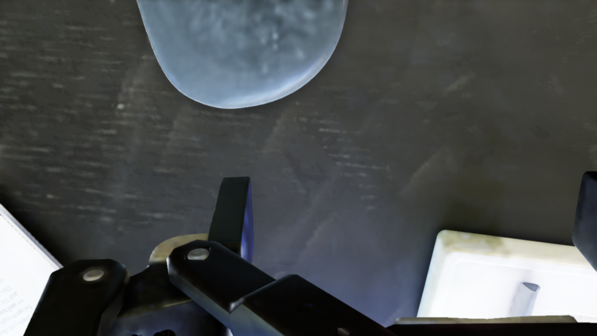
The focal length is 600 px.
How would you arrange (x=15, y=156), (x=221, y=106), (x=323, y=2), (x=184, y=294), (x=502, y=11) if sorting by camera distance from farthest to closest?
(x=15, y=156) > (x=502, y=11) > (x=221, y=106) > (x=323, y=2) > (x=184, y=294)

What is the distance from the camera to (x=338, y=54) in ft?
0.784

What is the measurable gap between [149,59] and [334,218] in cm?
10.3

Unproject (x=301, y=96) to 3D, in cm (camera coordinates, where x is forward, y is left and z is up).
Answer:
(24.5, -0.1, 2.9)

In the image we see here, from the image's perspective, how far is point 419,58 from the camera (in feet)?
0.785

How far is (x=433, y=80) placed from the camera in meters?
0.242

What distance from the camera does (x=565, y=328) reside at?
96 mm

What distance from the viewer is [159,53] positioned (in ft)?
0.663

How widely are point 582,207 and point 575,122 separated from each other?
0.105m

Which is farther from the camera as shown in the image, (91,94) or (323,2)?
(91,94)

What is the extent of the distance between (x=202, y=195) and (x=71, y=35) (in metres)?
0.084

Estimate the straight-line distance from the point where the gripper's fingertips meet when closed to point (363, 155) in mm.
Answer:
83

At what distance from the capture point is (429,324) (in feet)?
0.321

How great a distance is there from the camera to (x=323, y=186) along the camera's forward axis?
0.852ft

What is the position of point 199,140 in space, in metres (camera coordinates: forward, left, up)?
(0.253, 0.042, 0.012)

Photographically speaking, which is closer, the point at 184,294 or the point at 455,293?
the point at 184,294

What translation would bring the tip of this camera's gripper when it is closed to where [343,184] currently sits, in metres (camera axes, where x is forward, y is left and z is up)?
(0.087, 0.011, -0.002)

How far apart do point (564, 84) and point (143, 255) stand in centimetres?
19.4

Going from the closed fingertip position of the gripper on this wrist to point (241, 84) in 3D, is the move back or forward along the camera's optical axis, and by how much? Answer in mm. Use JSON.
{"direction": "forward", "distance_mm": 29}

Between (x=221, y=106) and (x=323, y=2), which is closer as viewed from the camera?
(x=323, y=2)

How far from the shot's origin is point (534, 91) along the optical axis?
244 mm

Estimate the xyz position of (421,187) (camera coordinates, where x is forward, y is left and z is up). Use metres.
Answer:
(0.259, -0.053, -0.008)

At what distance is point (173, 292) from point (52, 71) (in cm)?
16.4

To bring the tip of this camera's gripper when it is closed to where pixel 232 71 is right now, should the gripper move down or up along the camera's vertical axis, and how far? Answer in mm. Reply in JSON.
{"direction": "up", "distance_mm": 37}

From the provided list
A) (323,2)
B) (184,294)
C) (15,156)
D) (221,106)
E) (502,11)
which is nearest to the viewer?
(184,294)

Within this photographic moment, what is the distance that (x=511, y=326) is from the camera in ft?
0.317

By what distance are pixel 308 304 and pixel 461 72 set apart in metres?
0.172
